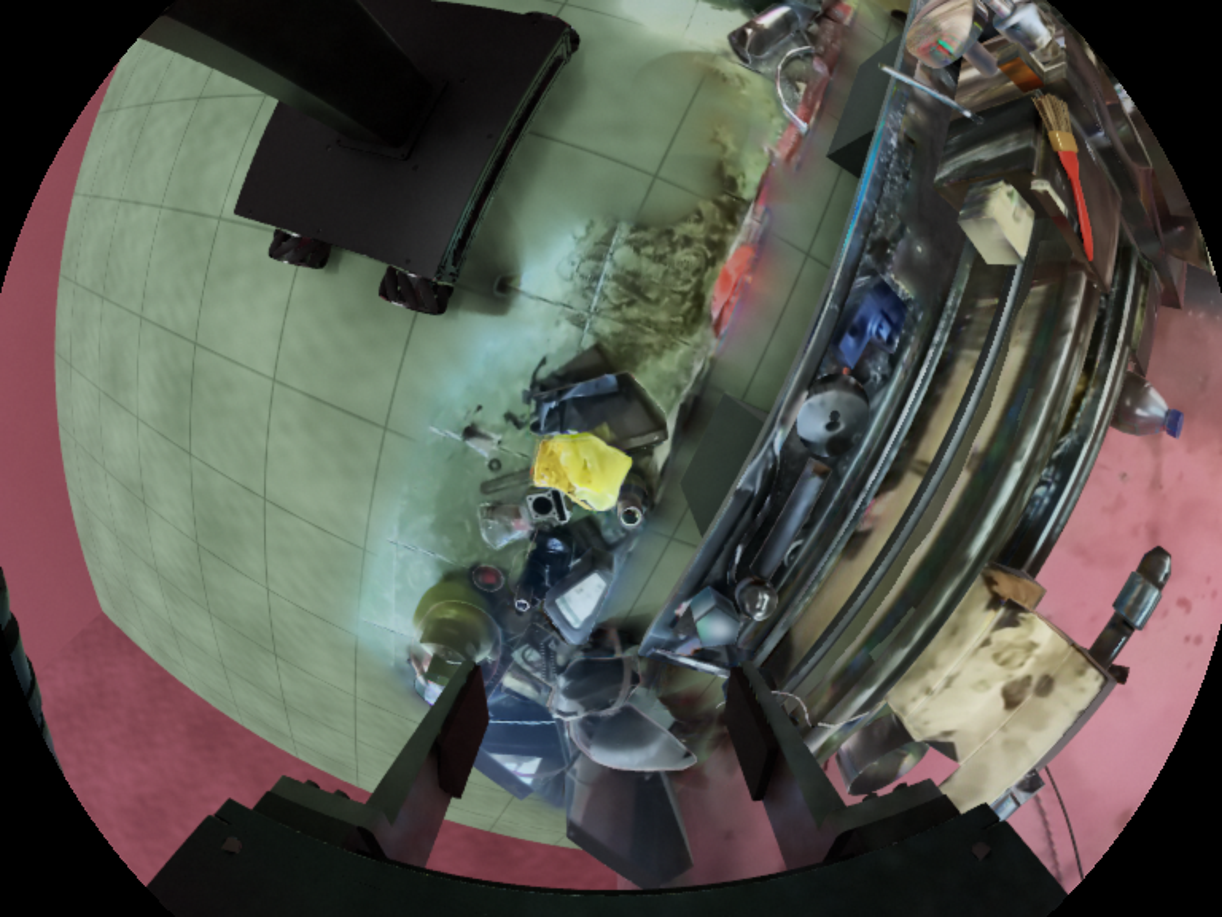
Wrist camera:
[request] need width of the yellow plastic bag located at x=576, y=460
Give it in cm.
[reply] My estimate is 19.5 cm.
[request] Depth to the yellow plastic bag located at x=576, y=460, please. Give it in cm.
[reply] Maybe 95.5 cm.
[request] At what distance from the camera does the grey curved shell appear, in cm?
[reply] Looks like 101.8 cm.
